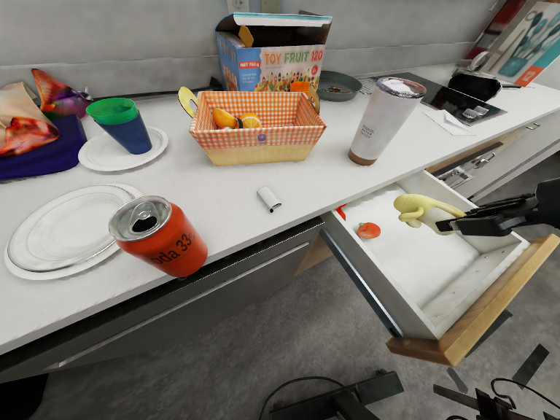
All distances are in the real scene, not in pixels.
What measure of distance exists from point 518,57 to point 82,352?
2091 mm

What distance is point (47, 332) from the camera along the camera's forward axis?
217mm

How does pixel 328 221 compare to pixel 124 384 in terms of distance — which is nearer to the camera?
pixel 328 221

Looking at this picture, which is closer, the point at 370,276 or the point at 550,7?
the point at 370,276

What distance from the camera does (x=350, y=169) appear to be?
16.29 inches

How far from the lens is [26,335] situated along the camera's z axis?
0.202 metres

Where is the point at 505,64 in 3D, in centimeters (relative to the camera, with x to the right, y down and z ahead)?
(128.4, -82.8, 93.2)

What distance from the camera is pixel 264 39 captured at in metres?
0.561

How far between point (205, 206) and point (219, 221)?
1.86 inches

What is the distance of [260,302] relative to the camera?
0.990 m

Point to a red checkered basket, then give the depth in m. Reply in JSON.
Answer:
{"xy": [273, 138], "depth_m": 0.336}

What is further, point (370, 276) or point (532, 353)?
point (532, 353)

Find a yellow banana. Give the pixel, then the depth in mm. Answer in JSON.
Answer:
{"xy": [416, 208], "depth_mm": 355}

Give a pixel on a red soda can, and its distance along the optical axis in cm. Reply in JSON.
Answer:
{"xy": [159, 229], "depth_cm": 15.8}

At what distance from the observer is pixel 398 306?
1.086ft

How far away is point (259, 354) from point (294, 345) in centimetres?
19.2

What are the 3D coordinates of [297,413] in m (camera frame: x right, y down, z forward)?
(0.076, 0.865, 0.695)

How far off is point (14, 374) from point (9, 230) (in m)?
0.217

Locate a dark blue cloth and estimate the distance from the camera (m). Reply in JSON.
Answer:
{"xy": [60, 161], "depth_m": 0.347}

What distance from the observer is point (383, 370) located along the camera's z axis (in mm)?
829

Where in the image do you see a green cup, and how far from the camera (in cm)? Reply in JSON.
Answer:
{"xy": [110, 112], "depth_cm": 35.5}

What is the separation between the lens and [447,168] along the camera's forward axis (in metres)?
0.669

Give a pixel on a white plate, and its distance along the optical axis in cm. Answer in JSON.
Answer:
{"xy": [74, 221], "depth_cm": 28.0}
